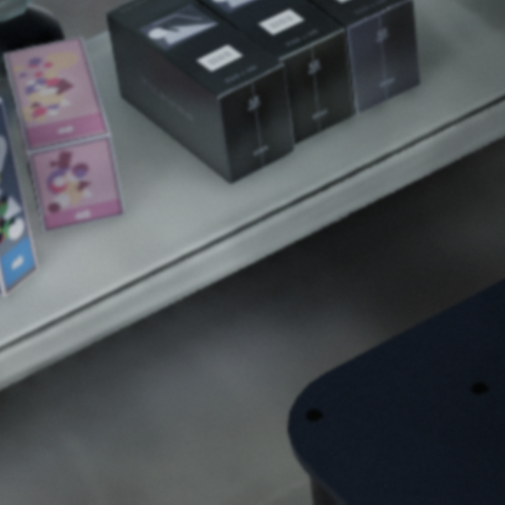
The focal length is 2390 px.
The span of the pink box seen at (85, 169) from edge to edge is 0.08 metres.
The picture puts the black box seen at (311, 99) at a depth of 2.19 metres.
